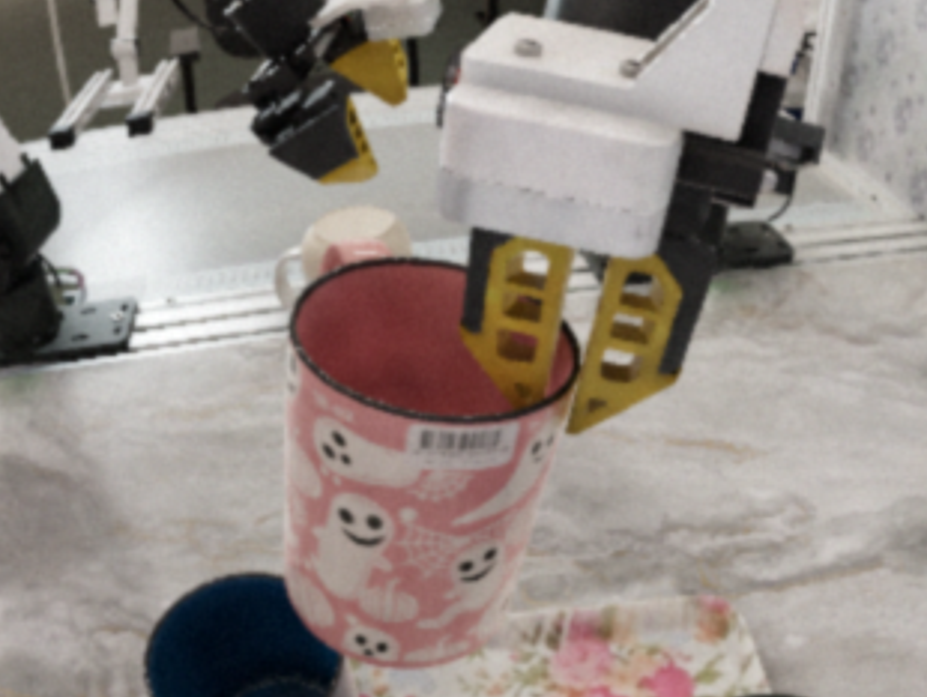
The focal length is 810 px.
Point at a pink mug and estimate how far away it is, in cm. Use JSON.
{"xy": [426, 483], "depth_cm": 21.1}
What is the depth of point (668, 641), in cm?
41.7
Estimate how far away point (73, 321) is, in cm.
61.1
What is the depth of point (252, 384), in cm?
57.9
